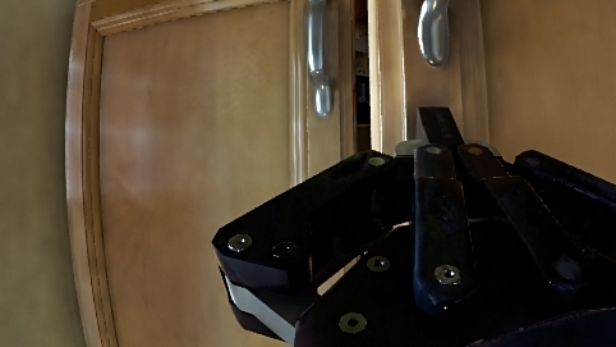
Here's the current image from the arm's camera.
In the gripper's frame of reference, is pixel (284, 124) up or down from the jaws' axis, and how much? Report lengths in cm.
You'd move 8cm down.
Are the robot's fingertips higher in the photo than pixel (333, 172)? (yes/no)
Yes.
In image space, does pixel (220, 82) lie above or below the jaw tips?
Pixel (220, 82) appears above the jaw tips in the picture.
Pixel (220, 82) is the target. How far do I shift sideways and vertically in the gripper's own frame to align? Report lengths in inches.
Move the gripper 6in left and 2in down.
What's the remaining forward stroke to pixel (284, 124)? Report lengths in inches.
About 7in, forward only.
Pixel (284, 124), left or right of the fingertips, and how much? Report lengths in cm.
9cm left.
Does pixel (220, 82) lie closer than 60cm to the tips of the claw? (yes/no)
Yes
